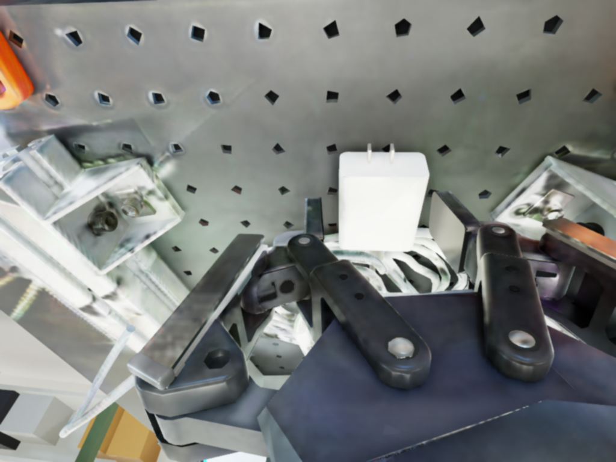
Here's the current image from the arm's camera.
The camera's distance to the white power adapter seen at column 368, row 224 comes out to 170 mm.
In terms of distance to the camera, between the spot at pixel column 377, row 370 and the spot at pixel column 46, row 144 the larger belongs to the spot at pixel column 46, row 144.
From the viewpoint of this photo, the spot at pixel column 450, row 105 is 145 mm away.
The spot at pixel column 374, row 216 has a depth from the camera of 165 mm.
